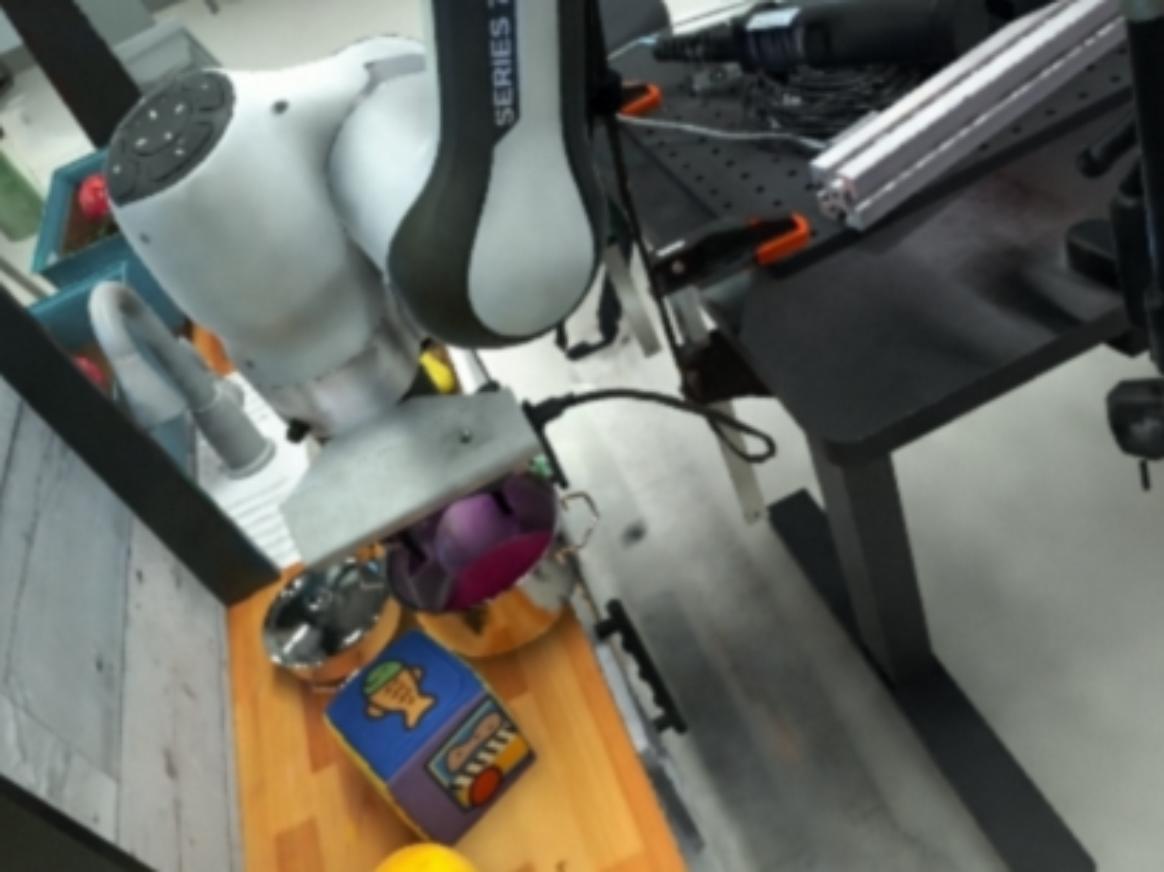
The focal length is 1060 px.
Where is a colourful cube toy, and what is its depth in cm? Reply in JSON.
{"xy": [407, 697], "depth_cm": 58.9}
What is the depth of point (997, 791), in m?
1.082
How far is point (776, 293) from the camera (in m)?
0.665
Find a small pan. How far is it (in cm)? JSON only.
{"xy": [367, 646], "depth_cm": 72.3}
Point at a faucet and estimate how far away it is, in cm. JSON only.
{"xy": [211, 399], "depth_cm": 90.4}
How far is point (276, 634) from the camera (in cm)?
74.2
